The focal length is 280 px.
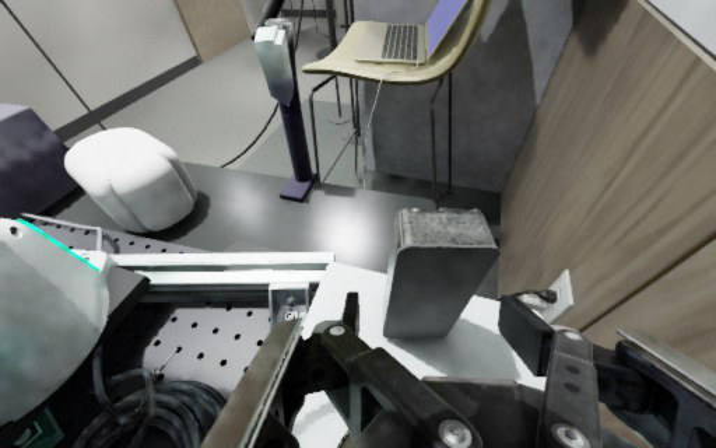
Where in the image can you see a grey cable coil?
[134,406]

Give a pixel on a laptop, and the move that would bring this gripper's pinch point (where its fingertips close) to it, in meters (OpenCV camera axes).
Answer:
[396,41], offset (0.084, -0.630, 0.745)

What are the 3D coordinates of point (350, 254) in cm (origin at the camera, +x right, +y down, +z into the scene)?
(-1.0, 3.9, 36.5)

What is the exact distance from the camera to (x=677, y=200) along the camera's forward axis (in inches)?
14.28

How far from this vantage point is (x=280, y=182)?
0.466 m

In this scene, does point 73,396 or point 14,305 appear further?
point 73,396

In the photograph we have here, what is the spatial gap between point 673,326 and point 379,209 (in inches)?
14.69

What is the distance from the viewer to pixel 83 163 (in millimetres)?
347

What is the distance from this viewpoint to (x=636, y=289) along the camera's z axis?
1.307ft

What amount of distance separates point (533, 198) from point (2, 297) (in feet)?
3.647

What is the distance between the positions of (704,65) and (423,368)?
20.93 inches

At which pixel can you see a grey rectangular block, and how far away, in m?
[455, 269], 0.155 m

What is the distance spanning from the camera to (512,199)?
1.204 metres

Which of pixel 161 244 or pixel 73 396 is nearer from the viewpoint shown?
pixel 73 396

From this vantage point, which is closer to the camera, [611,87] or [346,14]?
[611,87]

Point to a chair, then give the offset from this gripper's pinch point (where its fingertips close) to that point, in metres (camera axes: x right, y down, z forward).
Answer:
(343, 67), offset (-0.079, -0.468, 0.605)

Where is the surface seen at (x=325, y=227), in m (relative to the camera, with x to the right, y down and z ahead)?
(-0.046, 0.005, 0.397)

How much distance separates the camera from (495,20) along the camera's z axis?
0.967 metres

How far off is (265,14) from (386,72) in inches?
20.44

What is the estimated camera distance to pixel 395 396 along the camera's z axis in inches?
2.92

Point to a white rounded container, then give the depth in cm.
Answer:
(105,172), 33.2 cm

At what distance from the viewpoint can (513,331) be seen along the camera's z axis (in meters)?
0.139
